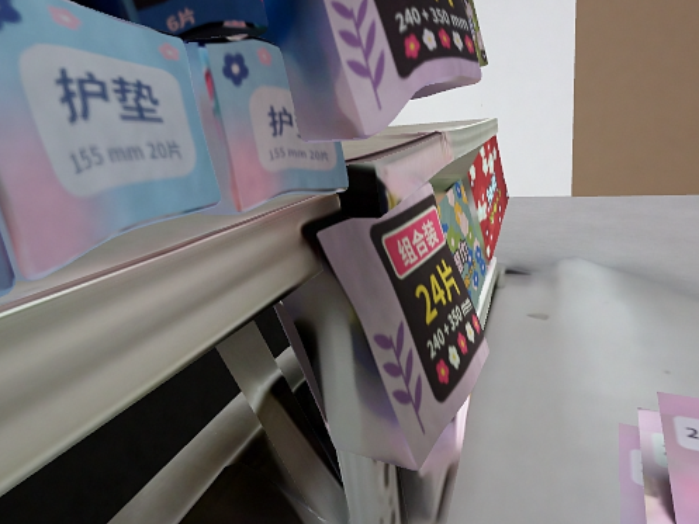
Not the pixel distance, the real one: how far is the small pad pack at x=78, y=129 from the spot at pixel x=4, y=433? 98mm.
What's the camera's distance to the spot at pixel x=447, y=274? 444mm.
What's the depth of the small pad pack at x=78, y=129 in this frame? 163mm.
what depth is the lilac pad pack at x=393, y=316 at 344mm.
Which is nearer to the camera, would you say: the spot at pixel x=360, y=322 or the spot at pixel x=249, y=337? The spot at pixel x=360, y=322.
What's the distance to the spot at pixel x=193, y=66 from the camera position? 236mm.
